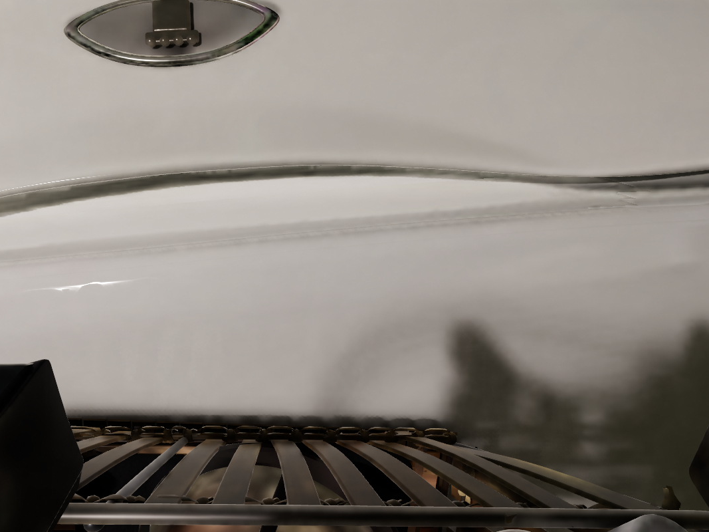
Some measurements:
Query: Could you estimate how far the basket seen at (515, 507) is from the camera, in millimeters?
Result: Approximately 134 millimetres.
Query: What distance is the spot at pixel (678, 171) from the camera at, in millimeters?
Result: Approximately 220 millimetres.
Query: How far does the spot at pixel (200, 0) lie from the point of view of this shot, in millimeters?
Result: Approximately 238 millimetres.
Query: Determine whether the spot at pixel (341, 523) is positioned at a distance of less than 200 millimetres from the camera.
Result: Yes.
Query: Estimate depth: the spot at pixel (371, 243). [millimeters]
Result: Approximately 213 millimetres.
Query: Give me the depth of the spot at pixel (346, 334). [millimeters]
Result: Approximately 218 millimetres.
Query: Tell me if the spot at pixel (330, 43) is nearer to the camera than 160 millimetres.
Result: No.
